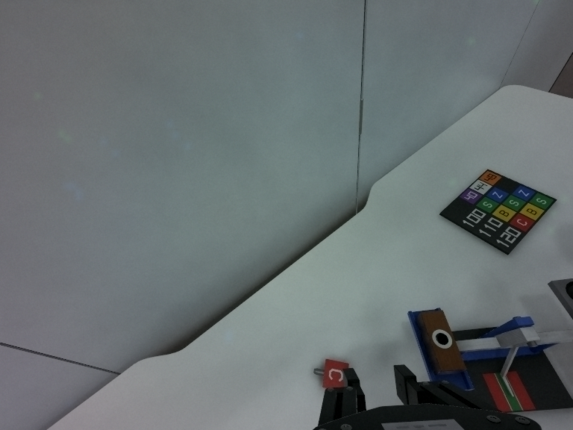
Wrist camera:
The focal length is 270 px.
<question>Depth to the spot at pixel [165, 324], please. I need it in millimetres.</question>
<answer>approx. 325 millimetres</answer>
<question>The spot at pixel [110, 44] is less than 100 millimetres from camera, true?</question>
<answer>no</answer>
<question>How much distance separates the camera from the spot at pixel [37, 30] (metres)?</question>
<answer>approx. 0.134 metres</answer>
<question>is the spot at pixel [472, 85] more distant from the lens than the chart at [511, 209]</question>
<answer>yes</answer>
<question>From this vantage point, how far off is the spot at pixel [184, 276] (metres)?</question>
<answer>approx. 0.297 metres</answer>
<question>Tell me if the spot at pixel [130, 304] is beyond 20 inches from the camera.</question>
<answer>no</answer>
